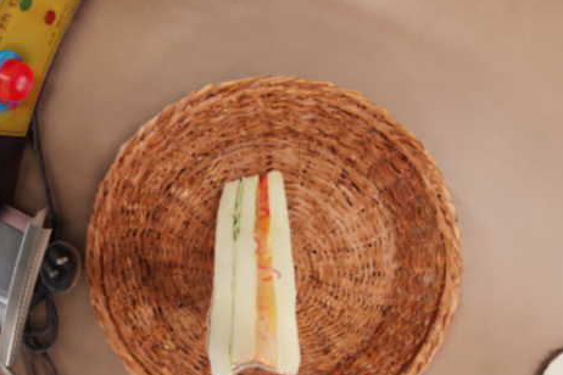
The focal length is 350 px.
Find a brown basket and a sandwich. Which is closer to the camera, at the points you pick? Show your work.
Brown basket: pixel (290, 91), depth ~ 22.5 cm
Sandwich: pixel (252, 289), depth ~ 20.3 cm
Comparison: 20.3 < 22.5
Answer: sandwich
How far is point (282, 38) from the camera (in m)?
0.277
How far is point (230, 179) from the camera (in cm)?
27.2
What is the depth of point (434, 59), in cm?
27.7
